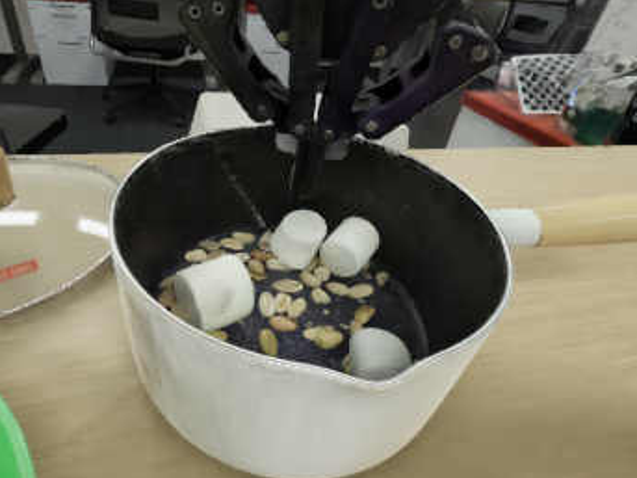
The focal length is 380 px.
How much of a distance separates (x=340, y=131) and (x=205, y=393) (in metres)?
0.12

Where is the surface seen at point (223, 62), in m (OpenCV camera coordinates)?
(-0.040, -0.074, 0.152)

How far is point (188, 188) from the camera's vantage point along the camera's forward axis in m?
0.21

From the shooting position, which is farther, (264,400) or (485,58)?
(485,58)

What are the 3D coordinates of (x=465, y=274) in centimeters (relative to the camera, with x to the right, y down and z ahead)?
(6.7, 1.6, 19.3)

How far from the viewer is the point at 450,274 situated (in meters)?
0.21

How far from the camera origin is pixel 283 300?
0.21m

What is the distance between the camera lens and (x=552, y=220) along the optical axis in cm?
19.4

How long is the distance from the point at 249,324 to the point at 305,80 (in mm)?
125

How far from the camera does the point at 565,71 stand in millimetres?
1127

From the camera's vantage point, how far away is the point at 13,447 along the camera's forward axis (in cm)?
8.3

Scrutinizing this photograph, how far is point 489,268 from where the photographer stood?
0.560ft

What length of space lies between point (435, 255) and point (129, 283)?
0.526ft

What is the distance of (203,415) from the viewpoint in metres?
0.13

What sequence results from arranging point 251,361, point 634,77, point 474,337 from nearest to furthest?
point 251,361
point 474,337
point 634,77

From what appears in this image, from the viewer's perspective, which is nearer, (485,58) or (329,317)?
(485,58)

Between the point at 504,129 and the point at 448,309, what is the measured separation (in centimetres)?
121.9
